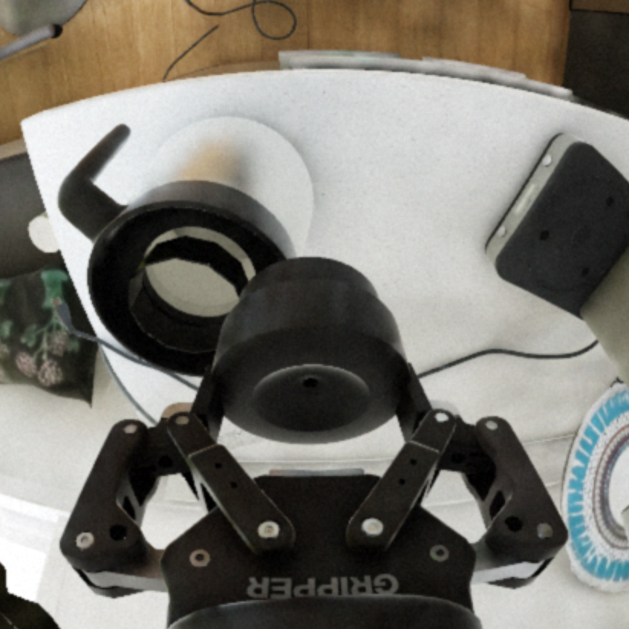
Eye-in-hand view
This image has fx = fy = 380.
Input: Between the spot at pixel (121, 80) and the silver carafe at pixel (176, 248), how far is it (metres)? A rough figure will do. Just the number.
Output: 1.20
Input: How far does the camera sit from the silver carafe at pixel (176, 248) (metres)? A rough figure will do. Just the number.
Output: 0.20
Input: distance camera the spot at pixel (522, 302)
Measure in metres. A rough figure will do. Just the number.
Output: 0.45
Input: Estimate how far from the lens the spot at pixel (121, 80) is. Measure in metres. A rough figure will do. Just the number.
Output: 0.97
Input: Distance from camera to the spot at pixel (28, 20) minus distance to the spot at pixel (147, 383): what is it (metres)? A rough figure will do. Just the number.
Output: 0.21
